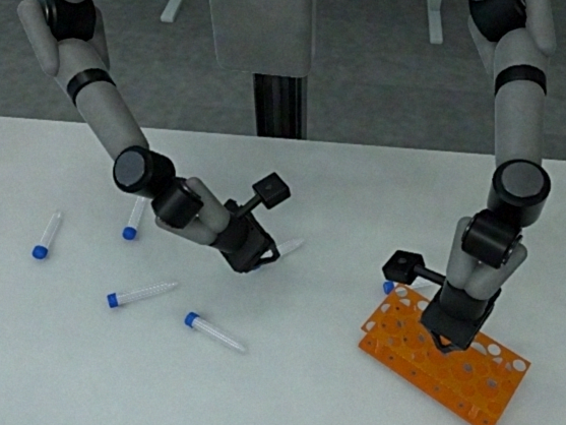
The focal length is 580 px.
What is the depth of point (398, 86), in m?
2.564
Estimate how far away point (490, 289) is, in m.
0.670
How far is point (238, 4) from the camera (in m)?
0.936
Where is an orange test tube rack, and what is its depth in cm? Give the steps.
Position in the image: (457, 388)
Opposite edges: (374, 312), (510, 399)
Apparent size = sqrt((510 - 374)^2 + (399 - 312)^2) = 161 px
True size ≈ 21.5 cm
Depth = focal length * true size / apparent size = 580 * 21.5 / 161 = 77.5 cm
